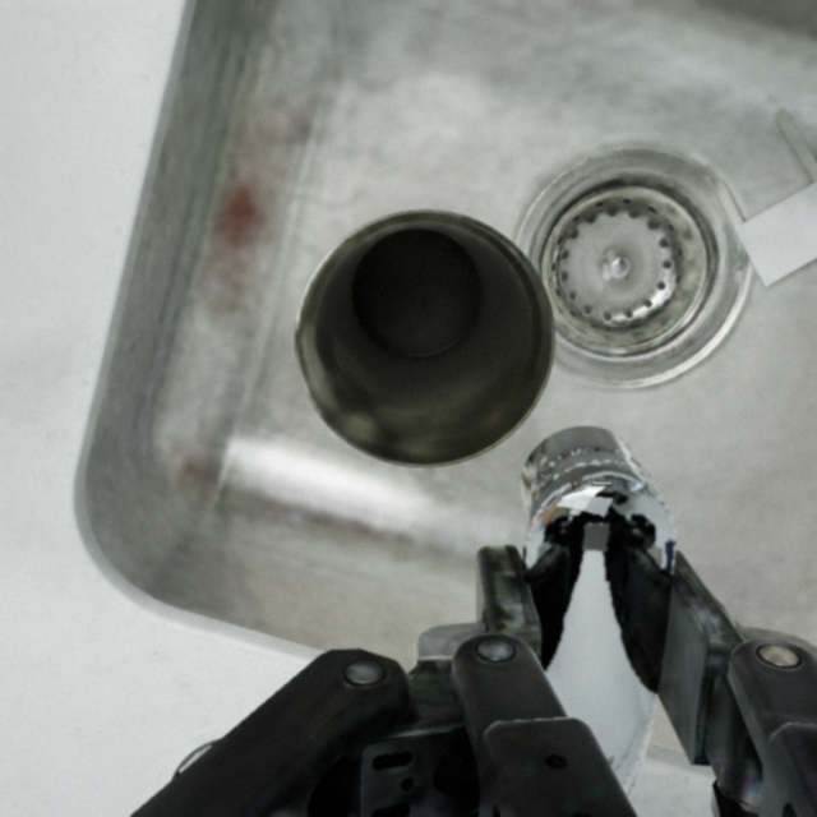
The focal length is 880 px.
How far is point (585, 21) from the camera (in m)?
0.39
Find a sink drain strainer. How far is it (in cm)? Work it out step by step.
Location: (633, 240)
Endpoints: (598, 189), (651, 344)
Size in pixels = √((651 − 598)² + (344 − 189)²) = 164 px
Physical size ≈ 8.2 cm
Distance = focal length × physical size / size in pixels = 880 × 8.2 / 164 = 44.0 cm
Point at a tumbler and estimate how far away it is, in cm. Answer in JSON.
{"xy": [416, 300], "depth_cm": 42.2}
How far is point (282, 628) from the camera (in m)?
0.34
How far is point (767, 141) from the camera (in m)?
0.41
